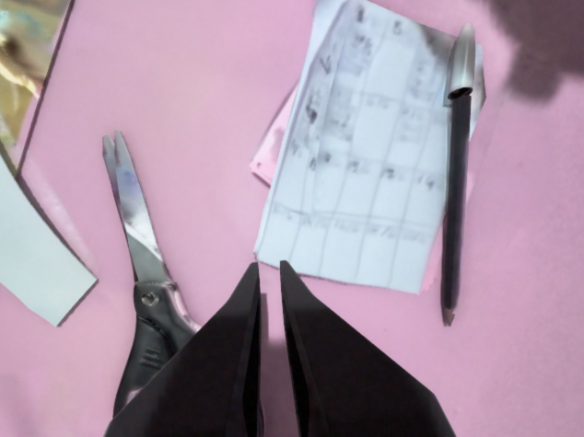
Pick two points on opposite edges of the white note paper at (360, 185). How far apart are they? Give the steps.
Physical size ≈ 16.2 cm
Edge pixels: (337, 281), (403, 16)
Size in pixels = √((403 − 337)² + (281 − 16)²) = 273 px
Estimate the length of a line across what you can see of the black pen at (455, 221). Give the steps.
Physical size ≈ 13.9 cm
Edge pixels: (450, 326), (462, 94)
Size in pixels = √((462 − 450)² + (326 − 94)²) = 232 px
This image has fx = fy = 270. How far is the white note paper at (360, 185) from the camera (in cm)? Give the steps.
Depth = focal length × physical size / size in pixels = 270 × 16.2 / 273 = 16.0 cm
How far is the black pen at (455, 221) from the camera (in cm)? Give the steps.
Depth = focal length × physical size / size in pixels = 270 × 13.9 / 232 = 16.2 cm
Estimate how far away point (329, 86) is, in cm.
15.4
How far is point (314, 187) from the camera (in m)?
0.162
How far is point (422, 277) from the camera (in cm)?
17.1
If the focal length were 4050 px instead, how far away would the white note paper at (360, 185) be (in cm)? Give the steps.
Depth = focal length × physical size / size in pixels = 4050 × 16.2 / 273 = 240.3 cm
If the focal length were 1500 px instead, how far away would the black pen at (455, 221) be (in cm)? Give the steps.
Depth = focal length × physical size / size in pixels = 1500 × 13.9 / 232 = 89.9 cm
